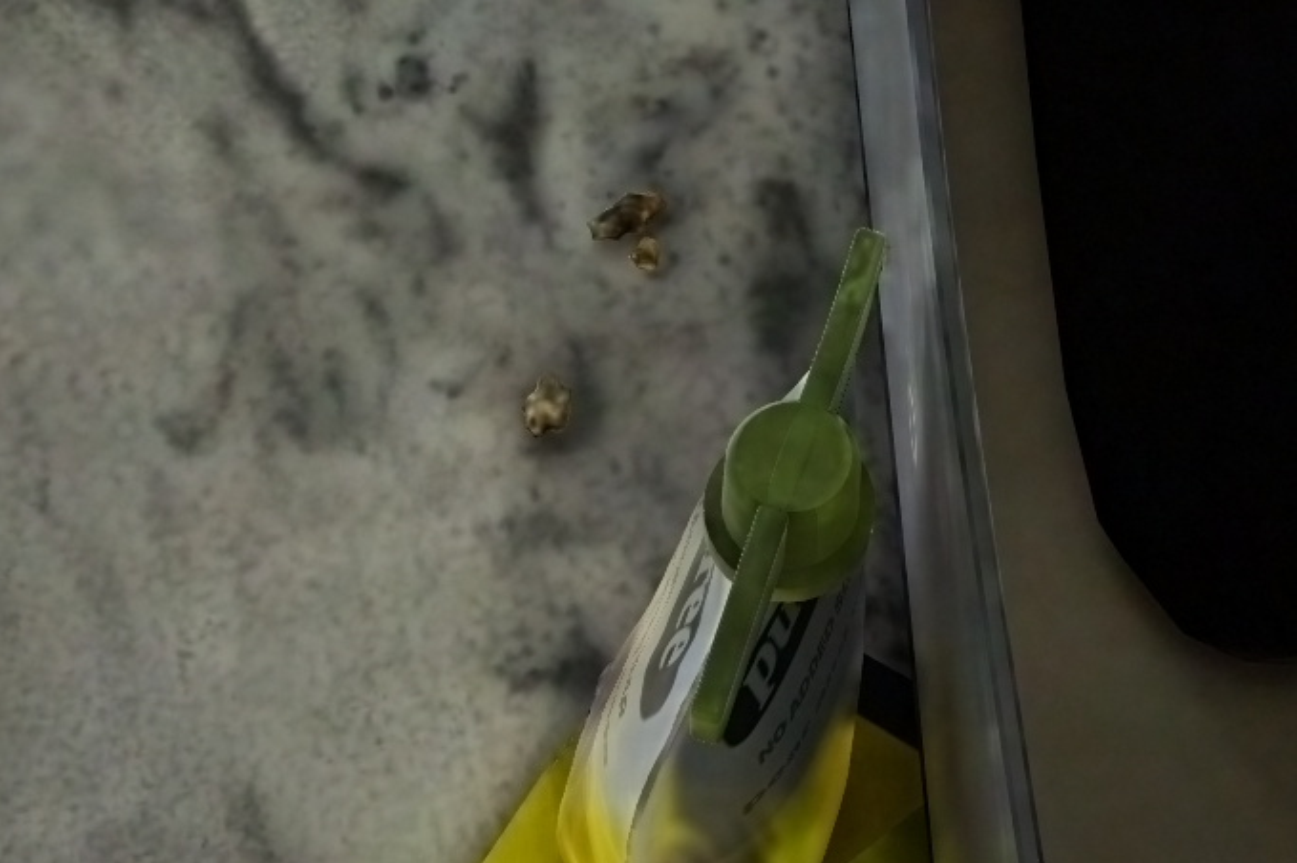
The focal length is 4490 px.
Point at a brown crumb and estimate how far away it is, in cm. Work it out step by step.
Position in the image: (610, 224)
Endpoints: (595, 240), (659, 194)
Size in pixels = sqrt((659 - 595)^2 + (240 - 194)^2) = 79 px
Physical size ≈ 1.1 cm
Distance = focal length * physical size / size in pixels = 4490 * 1.1 / 79 = 62.5 cm
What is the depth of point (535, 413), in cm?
62.9
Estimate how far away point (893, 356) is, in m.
0.62
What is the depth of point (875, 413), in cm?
63.6
